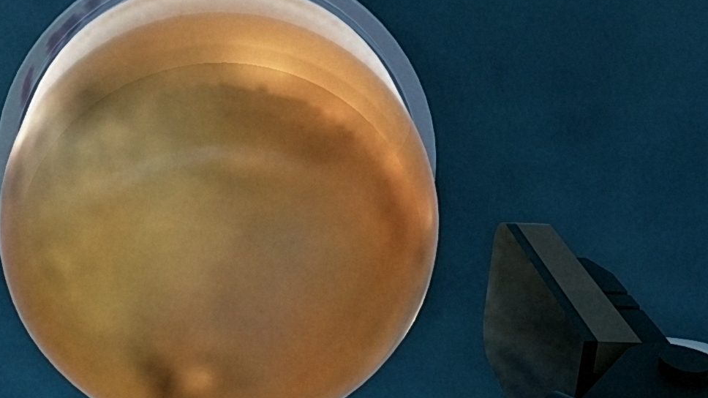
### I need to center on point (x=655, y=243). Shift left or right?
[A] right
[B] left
[A] right

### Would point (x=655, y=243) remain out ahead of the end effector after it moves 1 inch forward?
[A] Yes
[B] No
[A] Yes

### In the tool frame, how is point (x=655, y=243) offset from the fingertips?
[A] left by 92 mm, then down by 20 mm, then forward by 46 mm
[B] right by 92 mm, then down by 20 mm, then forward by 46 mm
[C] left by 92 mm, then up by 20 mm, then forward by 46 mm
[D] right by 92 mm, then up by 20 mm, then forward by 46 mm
[B] right by 92 mm, then down by 20 mm, then forward by 46 mm

